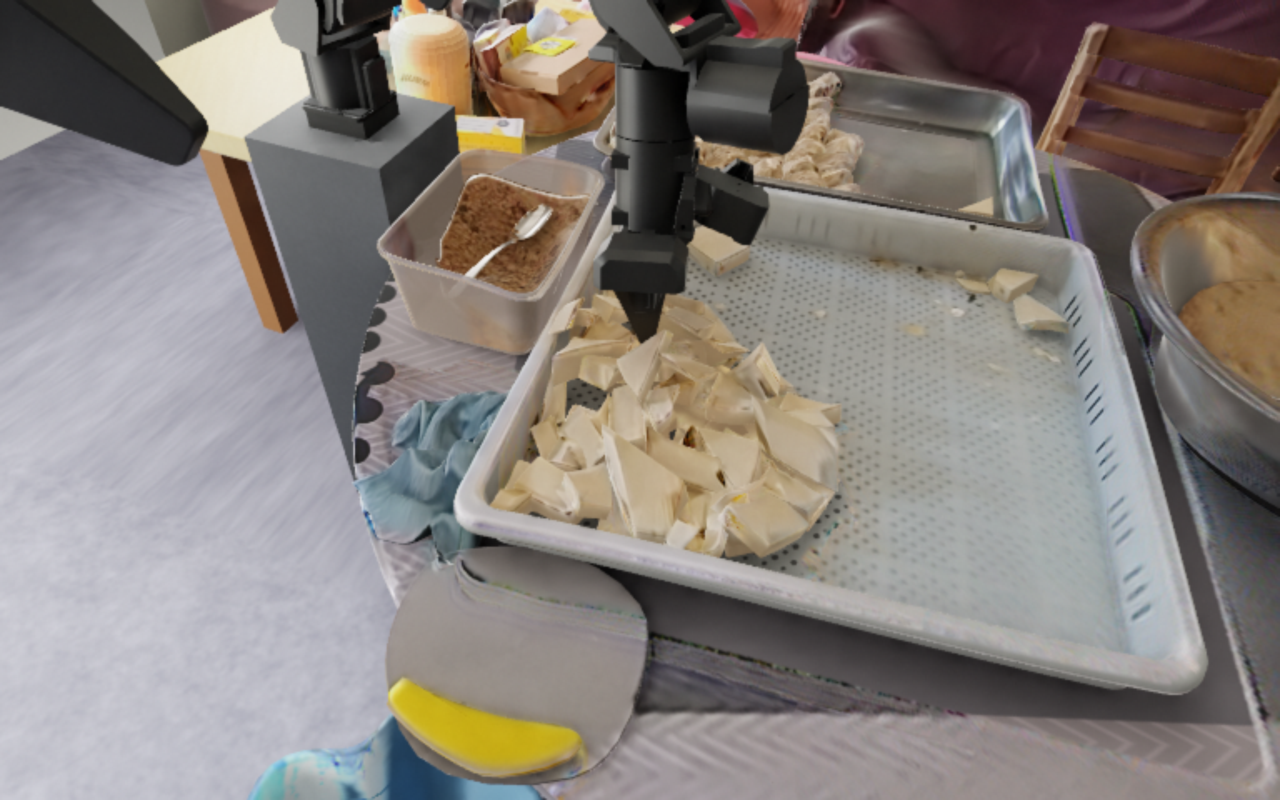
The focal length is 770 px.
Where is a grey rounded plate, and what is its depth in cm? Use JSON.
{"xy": [480, 679], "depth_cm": 46.2}
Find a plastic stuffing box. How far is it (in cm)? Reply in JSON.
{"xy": [514, 320], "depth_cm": 62.9}
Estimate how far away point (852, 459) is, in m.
0.601
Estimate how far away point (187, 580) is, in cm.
123.3
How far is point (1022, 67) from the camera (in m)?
1.928
